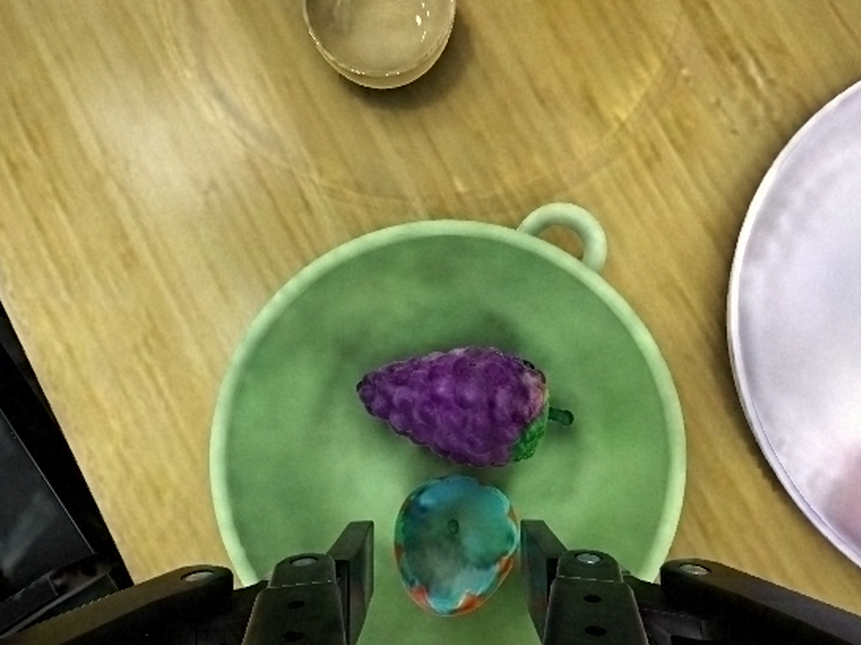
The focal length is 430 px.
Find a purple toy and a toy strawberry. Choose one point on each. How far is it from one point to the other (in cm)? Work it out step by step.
Purple toy: pixel (462, 396), depth ≈ 15.1 cm
Toy strawberry: pixel (437, 541), depth ≈ 14.0 cm
Gap across the image ≈ 4.7 cm
Depth gap = 15.1 − 14.0 = 1.1 cm
Total distance = √(gap across the image² + depth gap²) = √(4.7² + 1.1²) = 4.8 cm
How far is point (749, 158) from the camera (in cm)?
20.5
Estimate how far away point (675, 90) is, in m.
0.21
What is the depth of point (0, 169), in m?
0.20
